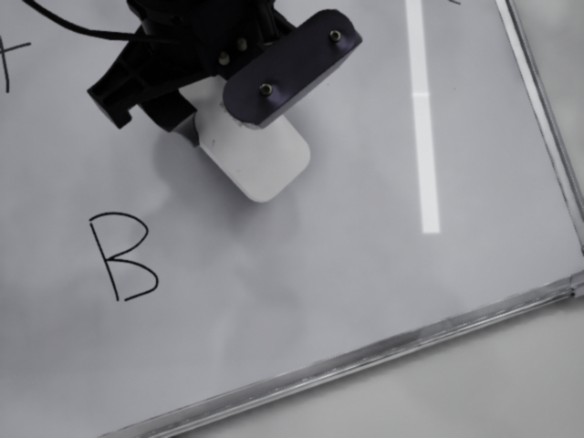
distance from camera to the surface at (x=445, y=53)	45.7 centimetres
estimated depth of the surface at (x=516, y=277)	43.6 centimetres
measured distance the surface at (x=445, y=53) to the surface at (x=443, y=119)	6.6 centimetres
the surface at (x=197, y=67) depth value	26.9 centimetres
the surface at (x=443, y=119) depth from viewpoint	44.6 centimetres
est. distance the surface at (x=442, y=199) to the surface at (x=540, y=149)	11.8 centimetres
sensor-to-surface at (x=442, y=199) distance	43.4 centimetres
